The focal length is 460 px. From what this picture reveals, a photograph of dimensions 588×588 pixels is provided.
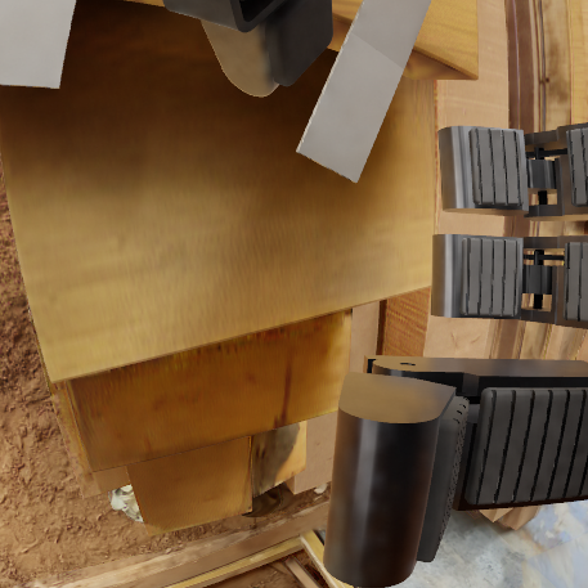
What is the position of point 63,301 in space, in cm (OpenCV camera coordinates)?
(-8.3, 0.2, 15.3)

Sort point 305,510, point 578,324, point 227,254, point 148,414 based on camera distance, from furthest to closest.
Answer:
point 305,510 > point 148,414 > point 227,254 > point 578,324

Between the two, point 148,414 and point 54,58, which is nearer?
point 54,58

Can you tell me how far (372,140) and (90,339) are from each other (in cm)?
12.2

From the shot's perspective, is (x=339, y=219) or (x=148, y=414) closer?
(x=339, y=219)

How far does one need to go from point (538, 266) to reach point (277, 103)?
112 mm

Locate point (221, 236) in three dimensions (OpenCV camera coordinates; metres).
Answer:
(-0.027, -0.022, 0.175)

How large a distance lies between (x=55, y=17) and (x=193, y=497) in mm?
396

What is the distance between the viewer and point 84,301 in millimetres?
157

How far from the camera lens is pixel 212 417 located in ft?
0.887

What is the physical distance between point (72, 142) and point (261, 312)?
0.100 metres

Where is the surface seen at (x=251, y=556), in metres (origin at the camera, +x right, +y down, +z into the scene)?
(-0.137, 0.917, 1.429)

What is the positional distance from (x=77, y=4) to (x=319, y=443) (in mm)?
723

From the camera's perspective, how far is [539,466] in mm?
69

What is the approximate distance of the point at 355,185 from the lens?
19.4 centimetres

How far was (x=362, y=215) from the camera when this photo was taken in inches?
7.84

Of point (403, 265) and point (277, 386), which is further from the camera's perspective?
point (277, 386)

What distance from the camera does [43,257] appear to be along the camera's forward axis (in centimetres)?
14.5

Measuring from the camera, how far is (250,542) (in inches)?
55.69

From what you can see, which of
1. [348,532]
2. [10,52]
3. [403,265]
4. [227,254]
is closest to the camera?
[348,532]

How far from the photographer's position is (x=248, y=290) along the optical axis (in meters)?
0.185

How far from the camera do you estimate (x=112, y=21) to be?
13.2 cm

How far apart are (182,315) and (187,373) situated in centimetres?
8.8
